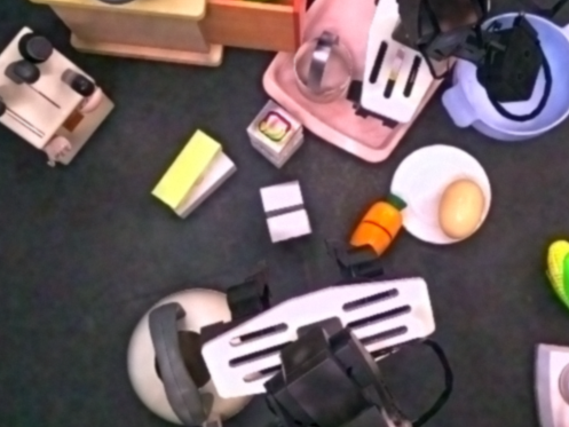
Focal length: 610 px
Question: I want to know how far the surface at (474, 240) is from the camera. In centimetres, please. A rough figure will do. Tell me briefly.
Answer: Depth: 60 centimetres.

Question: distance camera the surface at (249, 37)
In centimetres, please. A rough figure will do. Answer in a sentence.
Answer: It's roughly 61 centimetres from the lens.

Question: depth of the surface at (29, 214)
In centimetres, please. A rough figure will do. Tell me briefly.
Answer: 63 centimetres from the camera.

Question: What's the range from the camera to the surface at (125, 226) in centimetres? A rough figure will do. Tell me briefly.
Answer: About 62 centimetres.

